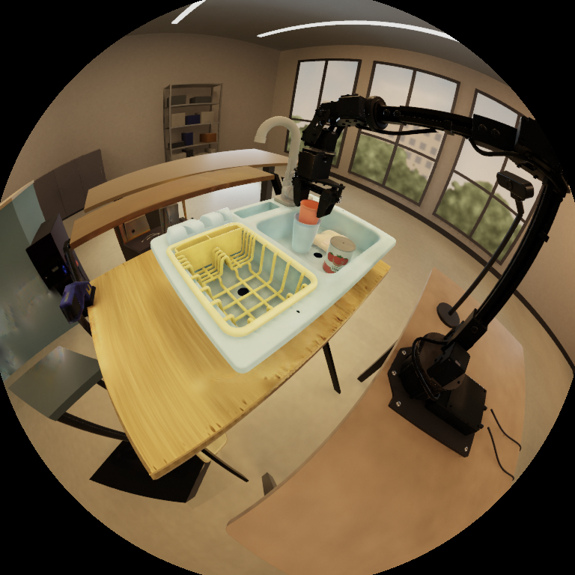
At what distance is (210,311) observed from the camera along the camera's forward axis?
198 millimetres

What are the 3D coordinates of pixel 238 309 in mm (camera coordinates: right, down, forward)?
(-67, 30, 278)

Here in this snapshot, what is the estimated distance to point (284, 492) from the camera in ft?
0.520

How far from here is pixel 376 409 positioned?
0.245 meters

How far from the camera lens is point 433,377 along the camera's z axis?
210 mm

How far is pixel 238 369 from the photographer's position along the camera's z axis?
171 millimetres

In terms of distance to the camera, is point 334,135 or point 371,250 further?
point 371,250

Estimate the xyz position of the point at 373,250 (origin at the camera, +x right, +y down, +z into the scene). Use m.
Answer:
(0.150, -0.064, 0.334)

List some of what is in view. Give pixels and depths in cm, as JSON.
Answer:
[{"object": "yellow dish rack", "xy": [214, 248], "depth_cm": 29.6}, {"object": "blue cup", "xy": [303, 243], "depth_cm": 37.2}]

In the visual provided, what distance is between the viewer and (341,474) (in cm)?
17.8

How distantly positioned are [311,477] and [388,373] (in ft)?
0.643

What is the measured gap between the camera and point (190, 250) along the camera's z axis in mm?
267

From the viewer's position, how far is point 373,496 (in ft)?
0.496

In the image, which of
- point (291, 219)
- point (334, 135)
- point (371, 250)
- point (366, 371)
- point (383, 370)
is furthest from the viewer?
point (366, 371)

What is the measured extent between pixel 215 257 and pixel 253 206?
0.163 m

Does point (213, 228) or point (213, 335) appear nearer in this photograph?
point (213, 335)

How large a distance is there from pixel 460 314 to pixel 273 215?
0.526 m

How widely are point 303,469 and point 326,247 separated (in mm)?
377
